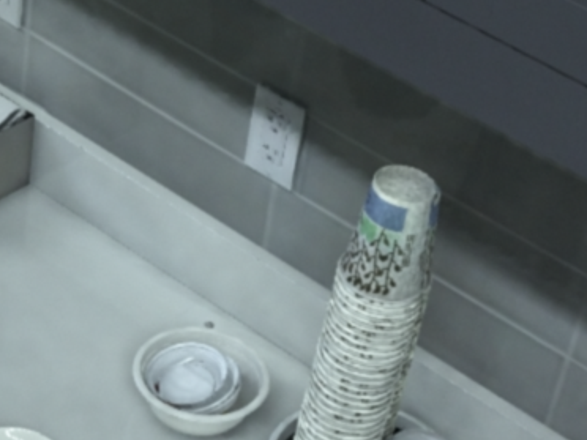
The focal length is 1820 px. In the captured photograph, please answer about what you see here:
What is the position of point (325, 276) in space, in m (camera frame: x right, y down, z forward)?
(0.037, 0.066, 2.109)

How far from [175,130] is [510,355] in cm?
49.4

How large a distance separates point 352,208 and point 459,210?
0.490ft

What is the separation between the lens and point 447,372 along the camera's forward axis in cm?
203.0

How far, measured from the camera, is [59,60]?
2.26 metres

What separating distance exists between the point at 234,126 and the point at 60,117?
0.979 ft

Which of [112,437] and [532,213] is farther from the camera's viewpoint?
[112,437]

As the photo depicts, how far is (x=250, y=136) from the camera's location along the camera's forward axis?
208.6 centimetres

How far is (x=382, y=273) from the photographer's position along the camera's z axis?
174.2 centimetres

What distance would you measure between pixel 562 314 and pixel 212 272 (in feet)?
1.58

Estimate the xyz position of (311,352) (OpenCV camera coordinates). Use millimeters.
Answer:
(21, 156, 2146)

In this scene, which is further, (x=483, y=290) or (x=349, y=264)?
(x=483, y=290)

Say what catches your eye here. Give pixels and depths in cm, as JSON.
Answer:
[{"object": "white round container", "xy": [174, 384], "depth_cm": 205.8}]

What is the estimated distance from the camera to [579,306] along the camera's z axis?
188.7 cm

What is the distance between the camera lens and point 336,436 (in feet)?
6.09

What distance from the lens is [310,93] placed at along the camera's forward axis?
2.01 m

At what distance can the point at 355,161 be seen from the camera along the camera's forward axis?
2005 mm

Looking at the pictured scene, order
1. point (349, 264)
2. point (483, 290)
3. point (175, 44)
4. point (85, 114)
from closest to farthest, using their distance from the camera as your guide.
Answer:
point (349, 264) → point (483, 290) → point (175, 44) → point (85, 114)
